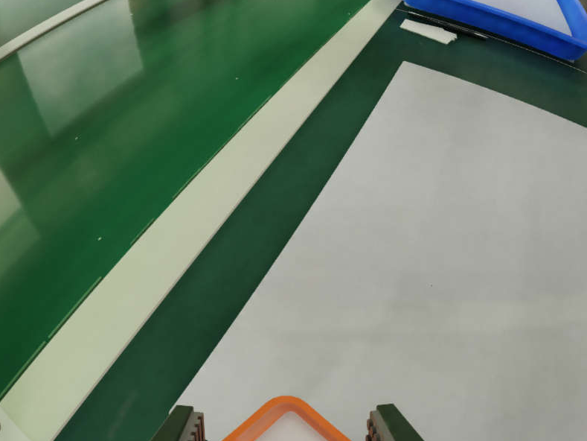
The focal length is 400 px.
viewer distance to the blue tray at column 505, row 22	0.44 m
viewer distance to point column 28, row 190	0.28 m
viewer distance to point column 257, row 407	0.18 m
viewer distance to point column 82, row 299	0.22 m
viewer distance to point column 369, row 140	0.31 m
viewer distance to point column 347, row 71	0.39 m
